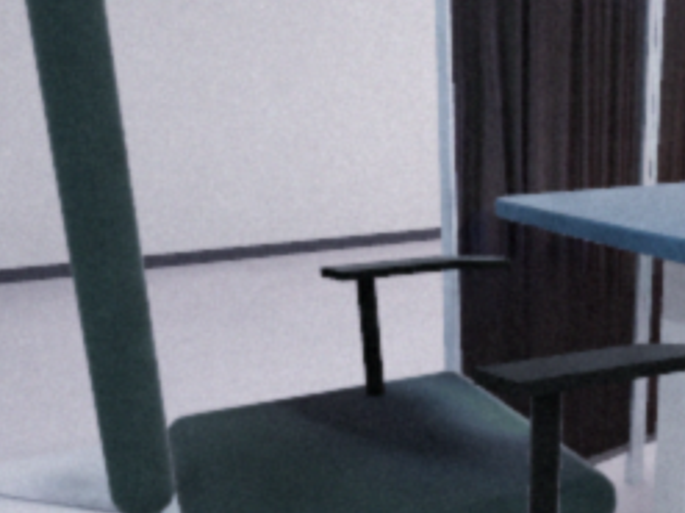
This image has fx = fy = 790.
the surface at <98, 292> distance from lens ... 661 mm
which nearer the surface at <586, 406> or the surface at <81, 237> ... the surface at <81, 237>
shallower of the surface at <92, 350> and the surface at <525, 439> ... the surface at <92, 350>
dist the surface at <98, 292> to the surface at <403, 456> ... 434 mm
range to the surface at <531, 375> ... 625 mm
